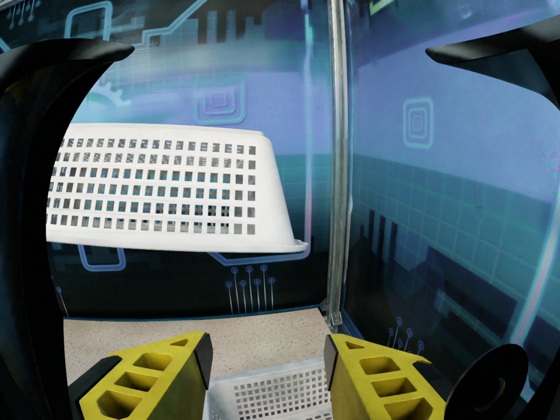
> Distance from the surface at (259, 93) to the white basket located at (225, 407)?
About 61.6 cm apart.
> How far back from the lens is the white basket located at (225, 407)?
Estimated at 36.5 cm.
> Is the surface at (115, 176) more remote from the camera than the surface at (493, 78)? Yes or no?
yes
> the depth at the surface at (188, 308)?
Close to 69.4 cm.
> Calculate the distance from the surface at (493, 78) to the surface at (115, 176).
My estimate is 71.3 cm.
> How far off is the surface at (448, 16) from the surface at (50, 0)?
87.6 cm
